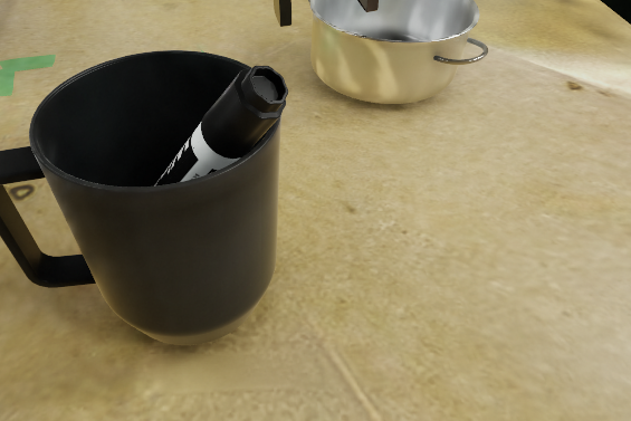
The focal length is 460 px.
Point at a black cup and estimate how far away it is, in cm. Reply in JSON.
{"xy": [220, 252], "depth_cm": 15.8}
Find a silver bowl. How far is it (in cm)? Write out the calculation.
Position in the image: (419, 51)
Edges: (311, 41), (468, 35)
Apparent size = sqrt((468 - 311)**2 + (41 - 35)**2) = 157 px
Actual size ~ 10.8 cm
Distance from the camera = focal length * actual size / apparent size = 460 * 10.8 / 157 = 31.6 cm
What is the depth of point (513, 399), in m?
0.196
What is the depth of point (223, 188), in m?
0.138
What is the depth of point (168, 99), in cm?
19.7
